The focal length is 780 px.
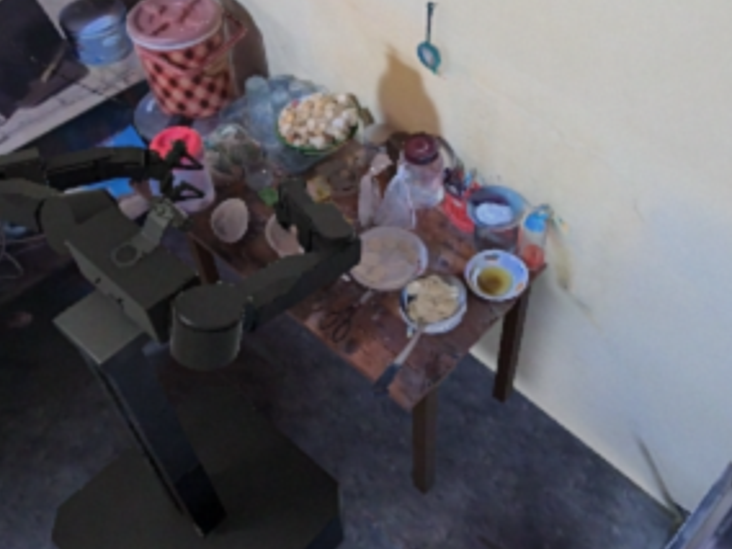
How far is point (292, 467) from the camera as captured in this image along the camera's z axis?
236.2cm

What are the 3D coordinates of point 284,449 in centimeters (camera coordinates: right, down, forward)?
(-23.1, 51.0, 239.7)

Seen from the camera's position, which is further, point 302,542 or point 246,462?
point 246,462

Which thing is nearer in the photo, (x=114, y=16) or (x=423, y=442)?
(x=423, y=442)

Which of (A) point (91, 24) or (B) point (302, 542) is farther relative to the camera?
(A) point (91, 24)

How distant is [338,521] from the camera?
7.585ft

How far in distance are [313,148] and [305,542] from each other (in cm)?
109.4

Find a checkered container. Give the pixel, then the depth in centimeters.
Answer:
[192, 65], 243.4 centimeters

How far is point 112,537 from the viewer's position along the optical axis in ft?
7.493

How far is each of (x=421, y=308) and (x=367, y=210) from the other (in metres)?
0.373

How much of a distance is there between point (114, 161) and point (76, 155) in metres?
0.084

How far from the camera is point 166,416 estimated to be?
179.6 cm

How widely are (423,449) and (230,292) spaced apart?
1.018 meters

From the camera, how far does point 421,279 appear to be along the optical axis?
2024 millimetres

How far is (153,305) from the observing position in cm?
145.3

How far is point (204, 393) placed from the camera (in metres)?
2.529

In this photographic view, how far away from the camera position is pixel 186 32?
2392 mm

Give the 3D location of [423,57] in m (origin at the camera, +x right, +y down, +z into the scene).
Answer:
(0.146, -0.553, 1.950)
